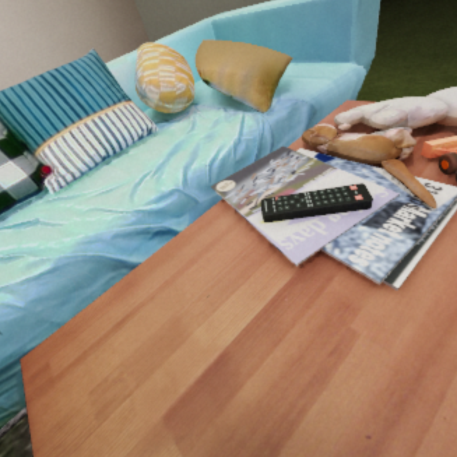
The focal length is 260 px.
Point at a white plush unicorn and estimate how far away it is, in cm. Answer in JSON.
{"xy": [394, 115], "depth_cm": 47.2}
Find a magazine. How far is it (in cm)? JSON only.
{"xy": [372, 246], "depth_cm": 34.8}
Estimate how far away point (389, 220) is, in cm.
37.2
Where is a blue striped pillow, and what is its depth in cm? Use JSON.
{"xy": [87, 127], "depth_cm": 88.4}
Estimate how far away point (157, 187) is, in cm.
70.6
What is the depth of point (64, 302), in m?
0.569
